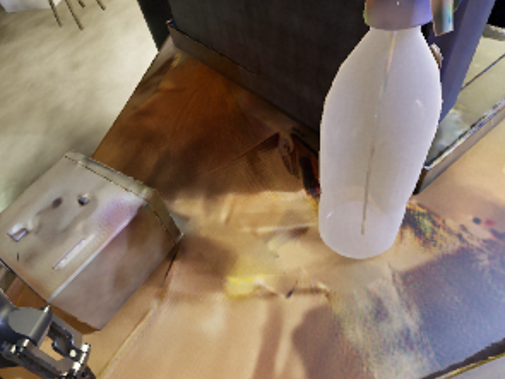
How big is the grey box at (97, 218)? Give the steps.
Actual span ≈ 14.2 cm
Endpoints: (31, 289), (135, 180)
Apparent span = √((135 − 31)² + (289 − 180)²) = 151 px
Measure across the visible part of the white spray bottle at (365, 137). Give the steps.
Actual span ≈ 7.3 cm
Endpoints: (320, 127), (427, 151)
Apparent span = √((427 − 320)² + (151 − 127)²) = 110 px
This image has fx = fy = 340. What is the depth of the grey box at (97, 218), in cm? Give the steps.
Distance from the camera = focal length × actual span / apparent span = 340 × 14.2 / 151 = 32.0 cm
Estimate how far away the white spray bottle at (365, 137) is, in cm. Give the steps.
Distance from the camera = focal length × actual span / apparent span = 340 × 7.3 / 110 = 22.6 cm
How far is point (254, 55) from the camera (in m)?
0.462
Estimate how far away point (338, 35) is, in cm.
32.2
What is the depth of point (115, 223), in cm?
33.3
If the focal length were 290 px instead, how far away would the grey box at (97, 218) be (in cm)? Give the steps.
Distance from the camera = focal length × actual span / apparent span = 290 × 14.2 / 151 = 27.3 cm
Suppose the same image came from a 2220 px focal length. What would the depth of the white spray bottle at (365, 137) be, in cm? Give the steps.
Distance from the camera = focal length × actual span / apparent span = 2220 × 7.3 / 110 = 147.3 cm
